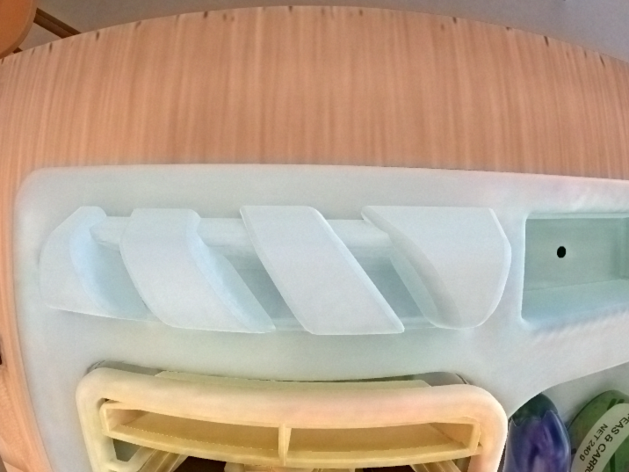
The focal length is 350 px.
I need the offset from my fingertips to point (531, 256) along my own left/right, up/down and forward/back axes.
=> 3.7 inches right, 3.0 inches up, 0.5 inches forward
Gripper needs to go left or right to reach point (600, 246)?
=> right
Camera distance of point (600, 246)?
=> around 4.9 inches
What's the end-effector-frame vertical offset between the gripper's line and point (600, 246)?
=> 3.1 inches up
